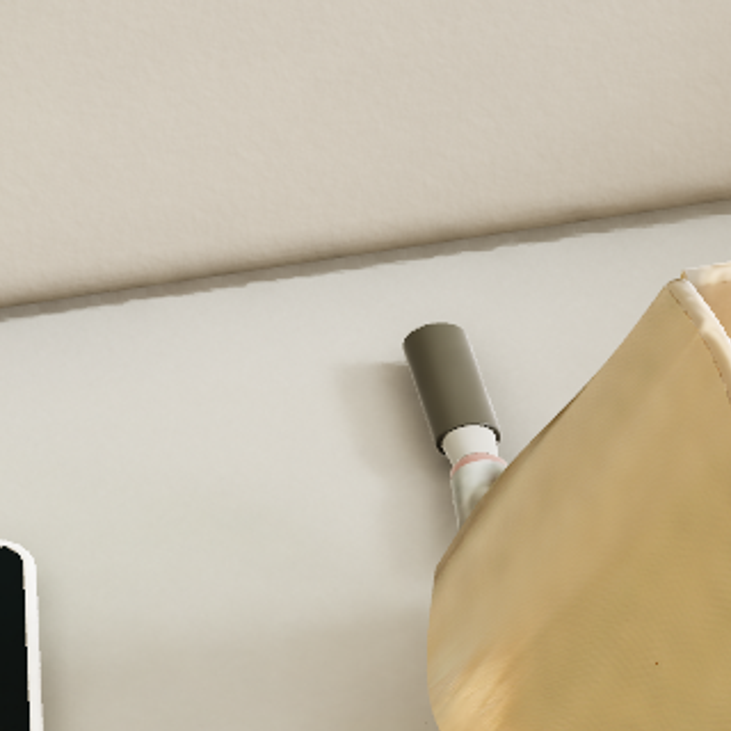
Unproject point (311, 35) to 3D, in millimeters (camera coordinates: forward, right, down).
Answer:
(2190, -17, -104)

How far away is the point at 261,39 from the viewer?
7.172ft

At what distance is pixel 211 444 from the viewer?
7.077ft

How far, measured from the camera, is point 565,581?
1.968 m

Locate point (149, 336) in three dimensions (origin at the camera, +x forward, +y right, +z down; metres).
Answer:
(2.204, -0.068, -0.009)

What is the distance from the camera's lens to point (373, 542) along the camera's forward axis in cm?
211.7

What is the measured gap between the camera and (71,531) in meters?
2.120

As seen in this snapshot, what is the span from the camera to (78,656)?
6.788 feet

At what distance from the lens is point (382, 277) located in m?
2.232

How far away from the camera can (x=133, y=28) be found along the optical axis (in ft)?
7.128

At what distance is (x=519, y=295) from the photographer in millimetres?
2225

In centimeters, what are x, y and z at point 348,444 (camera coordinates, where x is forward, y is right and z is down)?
(215.8, -0.5, 2.4)

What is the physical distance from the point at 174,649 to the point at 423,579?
3.25 inches
